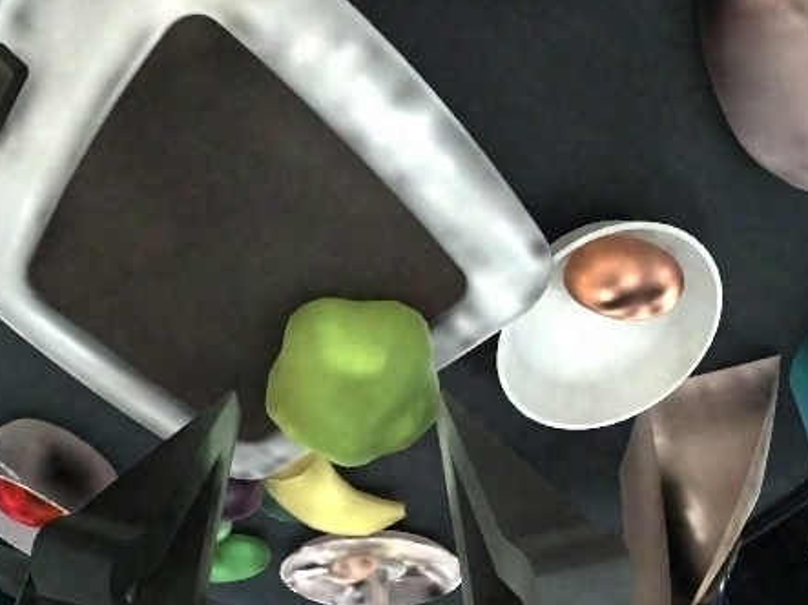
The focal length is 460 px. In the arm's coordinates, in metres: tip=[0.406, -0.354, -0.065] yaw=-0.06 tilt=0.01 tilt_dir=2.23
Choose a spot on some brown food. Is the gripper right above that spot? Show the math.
Brown food: at (655, 281)
Going straight down, the gripper lands at: (339, 356)
Offset right in the image ≈ 0.115 m
Offset up in the image ≈ 0.023 m
Image right, in the arm's axes = (cos(yaw), sin(yaw)) = (cos(-0.06), sin(-0.06)) = (0.998, -0.060)
Image up, in the arm's axes = (-sin(yaw), cos(yaw)) = (0.060, 0.998)
Move = offset right × image right + offset up × image up = 0.115 × (0.998, -0.060) + 0.023 × (0.060, 0.998) = (0.116, 0.016) m
New position = tip + move = (0.406, -0.354) + (0.116, 0.016) = (0.522, -0.338) m
Distance to move = √(0.116² + 0.016²) = 0.117 m
Lined up (within 0.02 m)? 0.117 ≥ 0.02, so no
